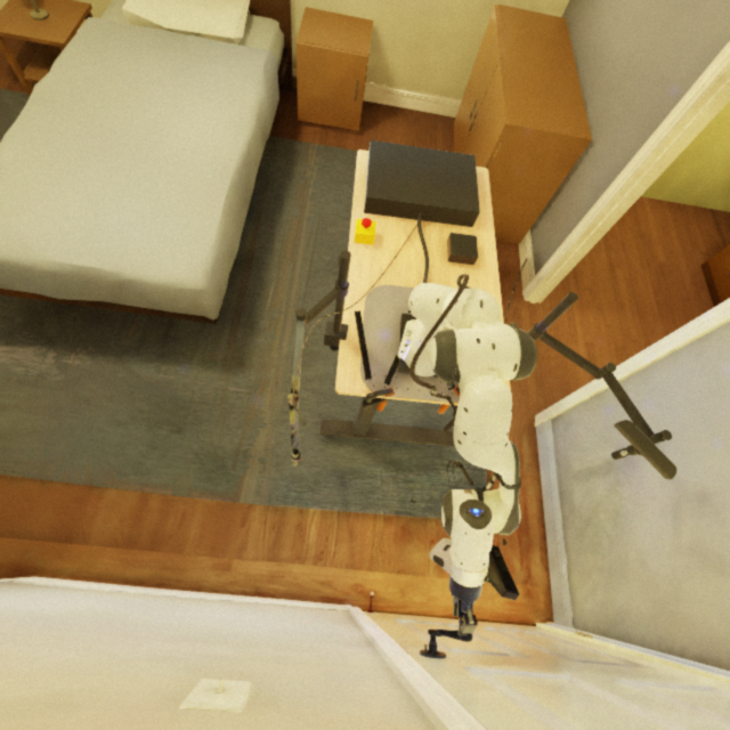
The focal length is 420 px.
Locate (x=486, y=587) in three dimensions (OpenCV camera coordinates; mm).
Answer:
(562, 1032, 1933)

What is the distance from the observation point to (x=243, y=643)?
94.2 centimetres

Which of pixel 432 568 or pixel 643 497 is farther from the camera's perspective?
pixel 432 568

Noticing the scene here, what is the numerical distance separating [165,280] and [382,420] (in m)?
1.218

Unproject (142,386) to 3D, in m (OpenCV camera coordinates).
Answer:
(-1.124, 0.106, 2.104)

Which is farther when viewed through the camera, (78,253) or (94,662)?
(78,253)

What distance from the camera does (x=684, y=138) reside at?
1599mm

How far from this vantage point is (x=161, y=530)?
6.088 ft

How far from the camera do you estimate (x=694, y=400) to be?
4.408 feet

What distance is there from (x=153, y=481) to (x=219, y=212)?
1.284 metres

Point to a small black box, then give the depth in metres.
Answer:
(459,246), 1.697 metres

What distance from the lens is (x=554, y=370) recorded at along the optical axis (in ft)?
8.096

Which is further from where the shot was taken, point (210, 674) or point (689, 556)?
point (689, 556)

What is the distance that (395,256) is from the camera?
170.5cm

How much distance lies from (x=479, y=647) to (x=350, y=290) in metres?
1.232

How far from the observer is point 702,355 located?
133.7cm

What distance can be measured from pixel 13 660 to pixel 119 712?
31.1 cm

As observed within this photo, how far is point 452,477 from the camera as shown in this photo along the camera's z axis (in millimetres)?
2118
